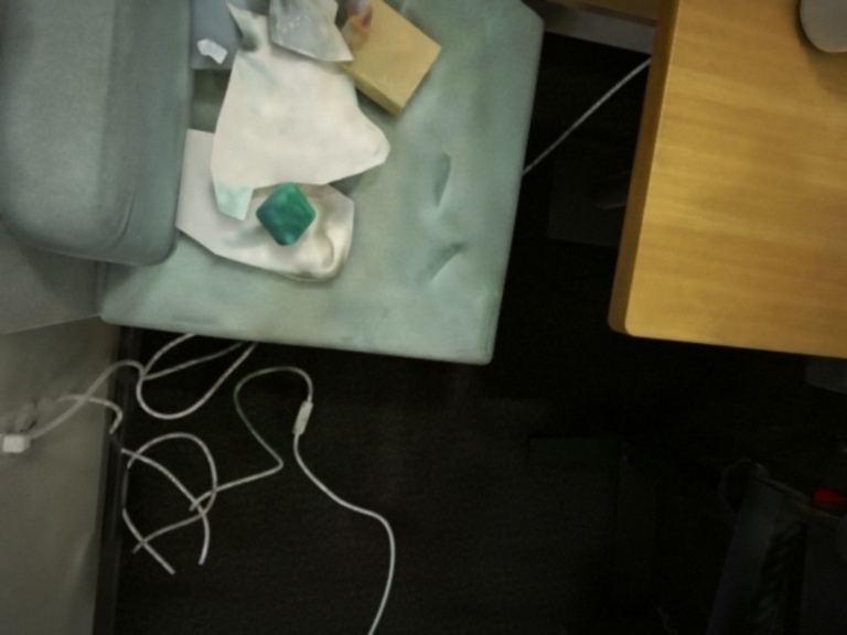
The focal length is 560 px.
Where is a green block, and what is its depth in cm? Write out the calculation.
Location: (281, 207)
Edge pixels: (270, 194), (303, 234)
Apparent span = √((303 − 270)² + (234 − 194)²) = 52 px
Actual span ≈ 6.0 cm
Depth = focal length × actual span ÷ apparent span = 560 × 6.0 ÷ 52 = 64.6 cm
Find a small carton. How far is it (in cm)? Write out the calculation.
Location: (382, 77)
Edge pixels: (344, 25), (420, 82)
Apparent span = √((420 − 344)² + (82 − 25)²) = 95 px
Actual span ≈ 11.7 cm
Depth = focal length × actual span ÷ apparent span = 560 × 11.7 ÷ 95 = 69.0 cm
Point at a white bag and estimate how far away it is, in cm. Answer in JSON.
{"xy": [311, 106], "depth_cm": 68.9}
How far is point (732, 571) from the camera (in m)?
0.329
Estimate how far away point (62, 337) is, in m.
0.826
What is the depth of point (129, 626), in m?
1.226
